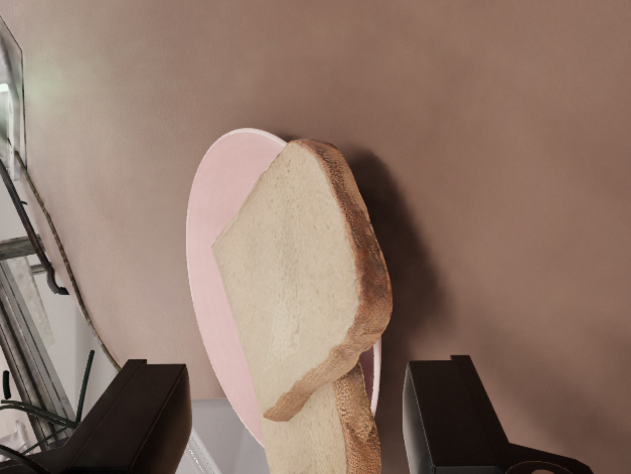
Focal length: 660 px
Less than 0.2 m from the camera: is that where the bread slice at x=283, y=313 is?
no

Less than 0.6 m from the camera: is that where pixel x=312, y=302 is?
yes

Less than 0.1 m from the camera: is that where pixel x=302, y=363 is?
no

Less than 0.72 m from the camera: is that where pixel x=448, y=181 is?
yes

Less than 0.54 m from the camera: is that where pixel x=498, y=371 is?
yes

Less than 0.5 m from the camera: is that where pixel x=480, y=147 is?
yes

